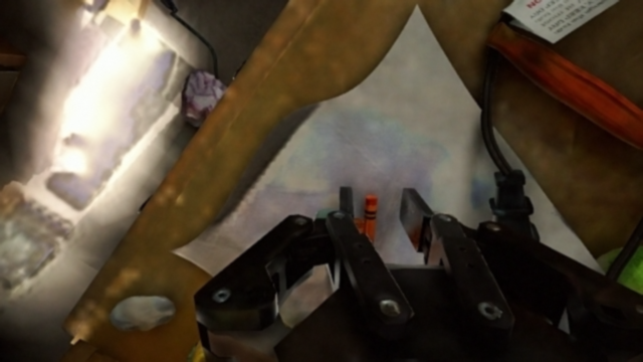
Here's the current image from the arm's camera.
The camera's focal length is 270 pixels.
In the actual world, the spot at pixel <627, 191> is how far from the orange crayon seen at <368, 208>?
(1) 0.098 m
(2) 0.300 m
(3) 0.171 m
(3) 0.171 m
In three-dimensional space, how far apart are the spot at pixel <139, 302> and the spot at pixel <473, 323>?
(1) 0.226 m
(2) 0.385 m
(1) 0.226 m
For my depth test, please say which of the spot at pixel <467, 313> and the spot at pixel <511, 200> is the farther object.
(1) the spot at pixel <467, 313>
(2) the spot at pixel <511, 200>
(2) the spot at pixel <511, 200>
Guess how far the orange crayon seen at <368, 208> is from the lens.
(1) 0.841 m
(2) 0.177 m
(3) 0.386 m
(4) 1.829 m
(2) 0.177 m
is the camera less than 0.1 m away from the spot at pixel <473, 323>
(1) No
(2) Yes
(2) Yes
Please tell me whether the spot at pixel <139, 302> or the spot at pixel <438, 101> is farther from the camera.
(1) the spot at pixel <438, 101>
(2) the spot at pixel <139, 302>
(2) the spot at pixel <139, 302>
